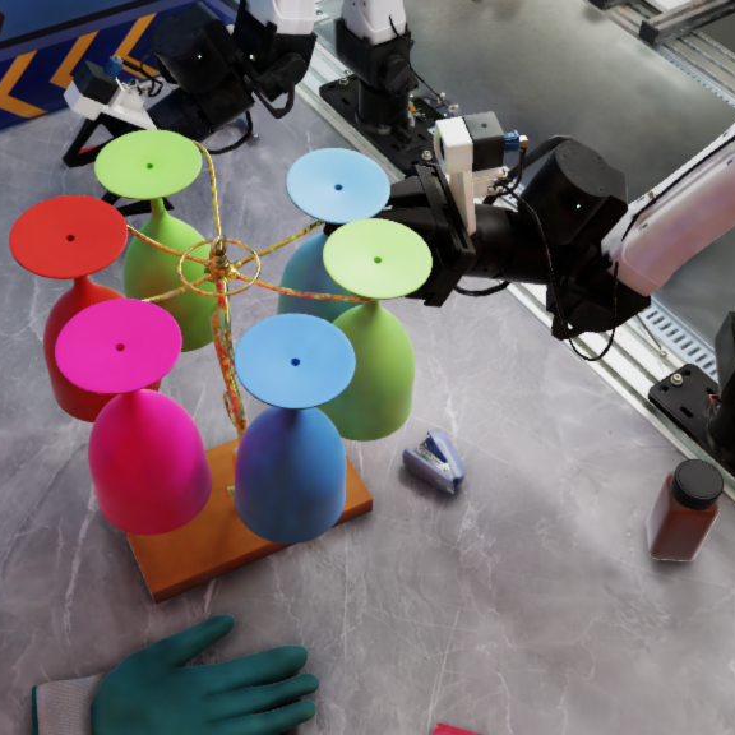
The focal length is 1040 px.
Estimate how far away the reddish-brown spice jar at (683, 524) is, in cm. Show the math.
Physical size ≈ 5.7 cm
Edge pixels: (652, 508), (706, 536)
Apparent size = sqrt((706 - 652)^2 + (536 - 508)^2) = 61 px
Depth = focal length * physical size / apparent size = 1040 * 5.7 / 61 = 97.2 cm
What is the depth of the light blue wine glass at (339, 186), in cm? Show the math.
Physical size ≈ 7.5 cm
Edge pixels: (285, 186), (390, 186)
Apparent size = 390 - 285 = 105 px
Depth = focal length * physical size / apparent size = 1040 * 7.5 / 105 = 74.3 cm
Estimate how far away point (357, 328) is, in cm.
75.4
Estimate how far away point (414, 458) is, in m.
0.992
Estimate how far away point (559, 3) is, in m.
1.564
